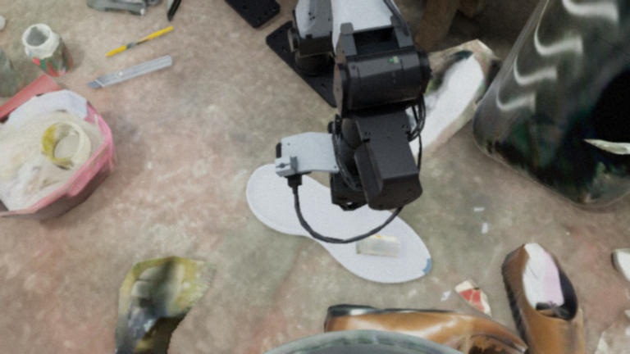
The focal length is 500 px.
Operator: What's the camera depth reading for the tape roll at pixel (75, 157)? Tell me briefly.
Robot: About 76.4 centimetres.
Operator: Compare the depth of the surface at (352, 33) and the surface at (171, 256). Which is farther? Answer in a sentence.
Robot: The surface at (171, 256), it's more distant.
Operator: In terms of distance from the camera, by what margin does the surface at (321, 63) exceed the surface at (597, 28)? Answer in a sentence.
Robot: The surface at (321, 63) is 37.1 centimetres farther back.
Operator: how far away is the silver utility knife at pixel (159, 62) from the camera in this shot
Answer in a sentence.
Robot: The camera is 94.2 centimetres from the silver utility knife at pixel (159, 62).
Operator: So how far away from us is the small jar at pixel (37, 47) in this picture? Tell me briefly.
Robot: About 86.0 centimetres.
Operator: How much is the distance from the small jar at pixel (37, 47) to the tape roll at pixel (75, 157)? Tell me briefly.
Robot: Straight line: 24.2 centimetres.
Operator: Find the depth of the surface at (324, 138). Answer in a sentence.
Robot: I'd say 61.6 centimetres.
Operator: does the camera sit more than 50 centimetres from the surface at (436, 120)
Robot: yes
